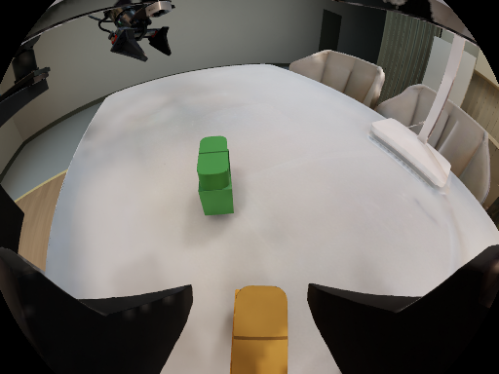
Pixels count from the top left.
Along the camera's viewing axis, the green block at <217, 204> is 18 cm out.
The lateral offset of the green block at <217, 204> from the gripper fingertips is 3 cm to the left.
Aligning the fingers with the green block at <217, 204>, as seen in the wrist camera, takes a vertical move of 5 cm up.
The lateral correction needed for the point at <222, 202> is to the left.
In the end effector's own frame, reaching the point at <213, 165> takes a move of 3 cm to the left, 8 cm up and 7 cm forward.
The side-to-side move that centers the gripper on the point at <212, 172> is 3 cm to the left.
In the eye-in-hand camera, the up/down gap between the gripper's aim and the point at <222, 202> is 5 cm up.
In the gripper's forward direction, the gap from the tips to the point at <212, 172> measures 6 cm.
